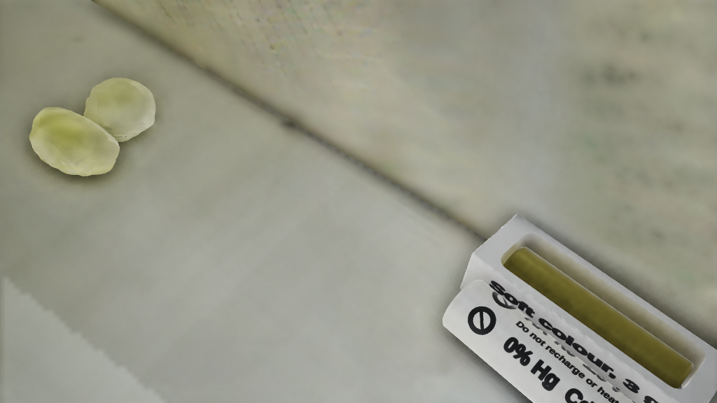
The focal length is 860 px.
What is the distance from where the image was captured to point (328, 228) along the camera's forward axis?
0.743 ft

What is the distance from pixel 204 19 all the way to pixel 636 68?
5.07 inches

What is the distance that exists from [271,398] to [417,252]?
58mm

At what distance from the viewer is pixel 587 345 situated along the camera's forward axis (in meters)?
0.20

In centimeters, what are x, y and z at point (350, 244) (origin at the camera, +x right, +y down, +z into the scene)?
(-0.2, 1.1, 22.4)

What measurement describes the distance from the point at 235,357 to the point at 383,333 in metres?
0.04

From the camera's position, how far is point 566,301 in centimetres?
20.3

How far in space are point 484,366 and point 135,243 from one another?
9.0 cm

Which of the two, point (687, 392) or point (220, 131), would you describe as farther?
point (220, 131)

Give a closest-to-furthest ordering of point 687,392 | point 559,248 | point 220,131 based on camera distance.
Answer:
1. point 687,392
2. point 559,248
3. point 220,131

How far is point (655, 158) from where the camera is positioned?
0.611 feet

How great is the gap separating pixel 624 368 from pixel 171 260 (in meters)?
0.11

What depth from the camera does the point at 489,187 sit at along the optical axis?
0.22 metres

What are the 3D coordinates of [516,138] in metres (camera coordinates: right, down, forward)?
(0.038, -0.015, 0.206)

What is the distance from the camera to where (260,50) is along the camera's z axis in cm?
24.4

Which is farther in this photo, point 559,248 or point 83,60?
point 83,60

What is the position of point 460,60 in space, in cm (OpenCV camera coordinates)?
(2.4, -3.3, 20.3)

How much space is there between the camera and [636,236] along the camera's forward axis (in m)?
0.20

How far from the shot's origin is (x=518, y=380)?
0.630 feet

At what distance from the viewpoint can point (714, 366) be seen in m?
0.19

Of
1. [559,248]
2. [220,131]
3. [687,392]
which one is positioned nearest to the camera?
[687,392]

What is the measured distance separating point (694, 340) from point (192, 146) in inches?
5.46

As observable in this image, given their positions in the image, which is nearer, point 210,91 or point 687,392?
point 687,392
